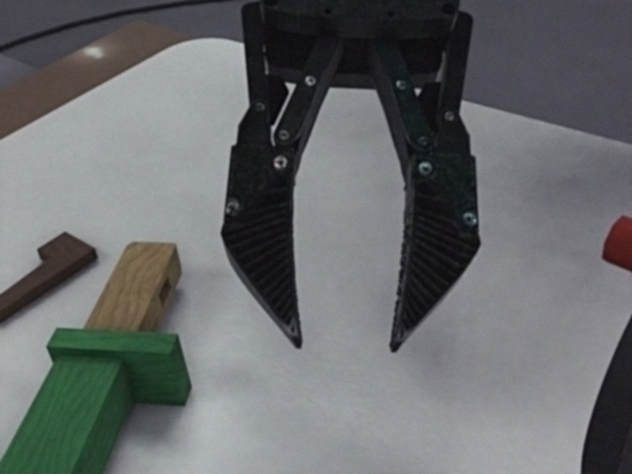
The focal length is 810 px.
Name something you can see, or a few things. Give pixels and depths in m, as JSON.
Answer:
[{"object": "long green beam", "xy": [87, 406], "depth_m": 0.326}, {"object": "wedge", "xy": [70, 259], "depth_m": 0.437}]

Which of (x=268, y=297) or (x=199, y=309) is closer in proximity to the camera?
(x=268, y=297)

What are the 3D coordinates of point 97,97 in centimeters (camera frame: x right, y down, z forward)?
(-16.2, -10.3, 60.3)

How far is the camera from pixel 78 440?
31.3 cm

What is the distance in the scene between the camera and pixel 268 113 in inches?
12.49

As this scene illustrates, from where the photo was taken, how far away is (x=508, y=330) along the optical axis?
0.38m

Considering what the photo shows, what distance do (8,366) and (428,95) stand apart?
0.767 ft

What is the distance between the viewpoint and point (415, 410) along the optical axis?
1.139 feet

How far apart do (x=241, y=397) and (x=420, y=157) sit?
0.443 feet

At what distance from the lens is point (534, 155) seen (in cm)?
49.5

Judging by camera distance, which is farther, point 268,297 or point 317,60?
point 317,60

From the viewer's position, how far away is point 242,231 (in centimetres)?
30.4

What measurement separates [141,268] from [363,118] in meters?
0.21

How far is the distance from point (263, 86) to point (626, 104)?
74.18 inches

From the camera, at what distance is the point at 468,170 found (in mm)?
308

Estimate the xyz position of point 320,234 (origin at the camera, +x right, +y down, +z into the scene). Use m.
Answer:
(0.003, -0.001, 0.450)

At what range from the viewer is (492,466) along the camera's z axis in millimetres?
322

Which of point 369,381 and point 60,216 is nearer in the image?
point 369,381
